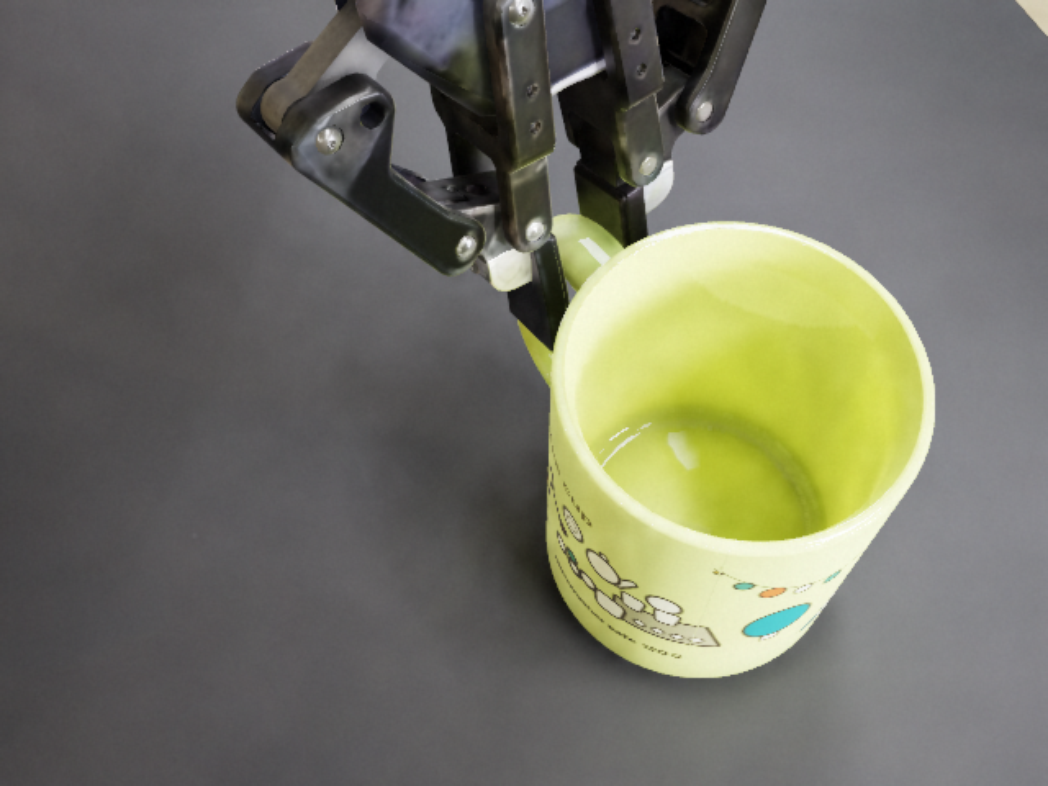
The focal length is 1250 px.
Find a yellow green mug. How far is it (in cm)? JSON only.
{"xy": [683, 416], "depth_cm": 37.2}
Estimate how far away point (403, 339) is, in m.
0.410
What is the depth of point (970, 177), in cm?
44.5
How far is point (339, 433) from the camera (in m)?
0.390
